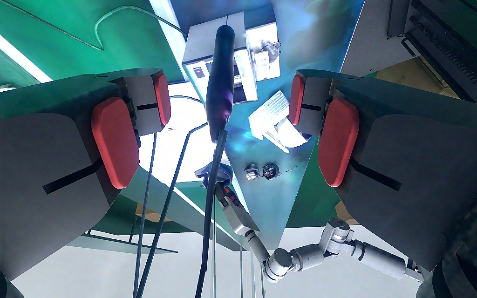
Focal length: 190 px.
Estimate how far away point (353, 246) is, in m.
0.725
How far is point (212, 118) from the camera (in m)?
0.254
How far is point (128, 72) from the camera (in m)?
0.129
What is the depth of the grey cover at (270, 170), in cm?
101.0
